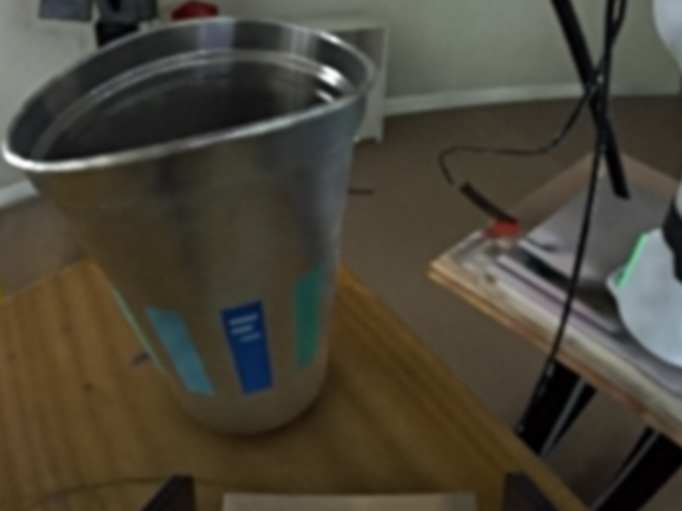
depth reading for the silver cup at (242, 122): 18.2 centimetres.
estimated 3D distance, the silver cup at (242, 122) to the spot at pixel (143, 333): 8.1 centimetres.
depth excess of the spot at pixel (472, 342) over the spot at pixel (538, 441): 52.8 centimetres.
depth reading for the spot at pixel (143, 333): 15.0 centimetres.
